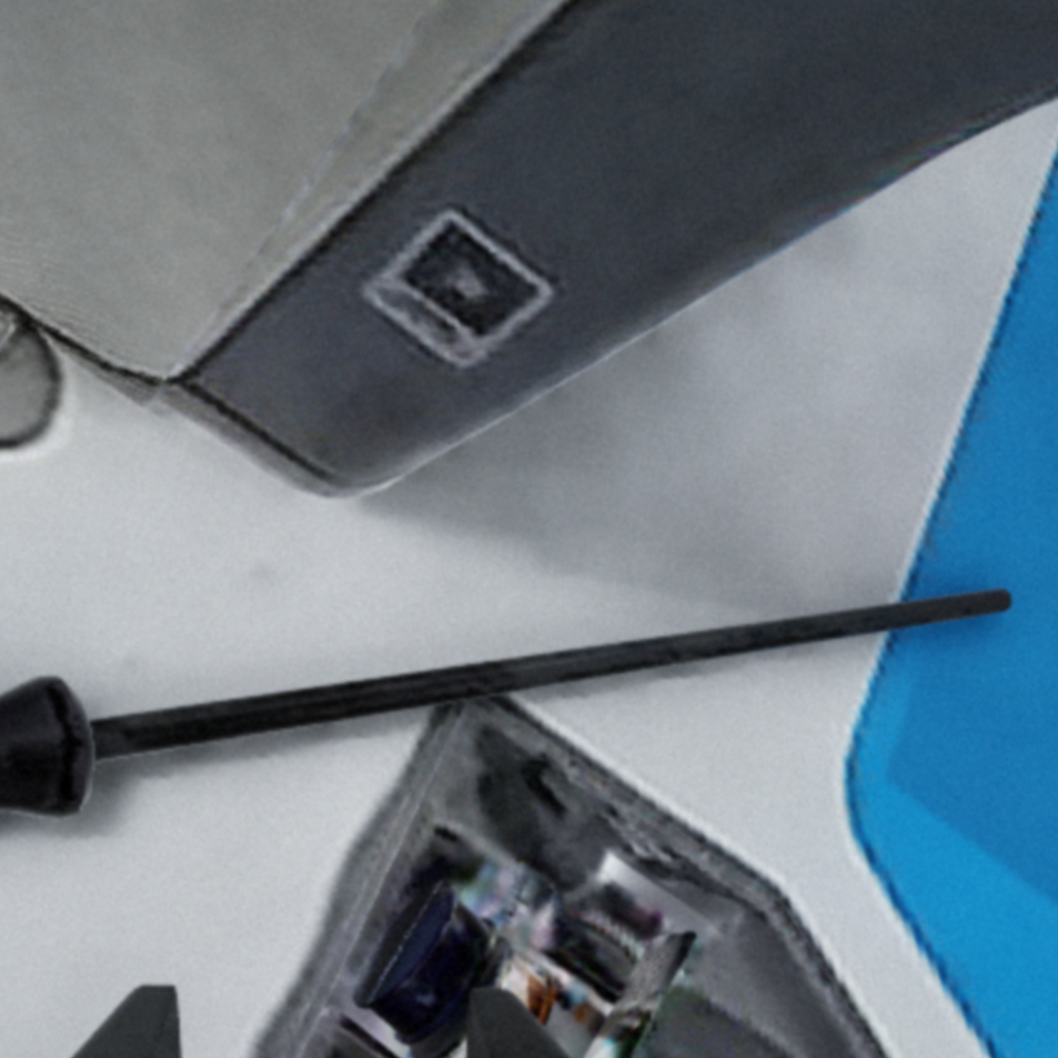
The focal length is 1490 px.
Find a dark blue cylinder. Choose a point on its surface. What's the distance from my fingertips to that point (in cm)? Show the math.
Where the fingertips would meet: at (323, 1050), depth ≈ 11.4 cm
Dark blue cylinder: at (412, 996), depth ≈ 20.2 cm
Ahead = object depth − fingertip depth = 20.2 − 11.4 = 8.8 cm
Right of the fingertips ≈ 1.3 cm
Down from the fingertips ≈ 1.4 cm
Distance = √(ahead² + right² + down²) = √(8.8² + 1.3² + 1.4²) = 9.0 cm
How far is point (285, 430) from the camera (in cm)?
20.4
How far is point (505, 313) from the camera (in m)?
0.163
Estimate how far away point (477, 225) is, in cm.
15.4
